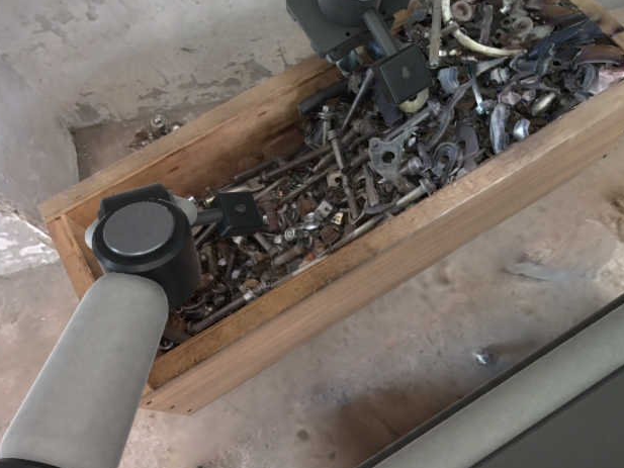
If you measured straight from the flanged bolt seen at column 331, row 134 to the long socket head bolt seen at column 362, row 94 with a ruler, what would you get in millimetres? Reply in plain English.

The estimated distance from the long socket head bolt seen at column 362, row 94 to the flanged bolt seen at column 331, row 134 is 57 millimetres.

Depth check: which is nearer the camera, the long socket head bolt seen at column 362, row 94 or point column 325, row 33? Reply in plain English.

For the long socket head bolt seen at column 362, row 94 versus point column 325, row 33, closer to the camera is point column 325, row 33.

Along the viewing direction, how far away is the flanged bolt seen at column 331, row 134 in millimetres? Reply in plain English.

The image puts the flanged bolt seen at column 331, row 134 at a depth of 631 millimetres.

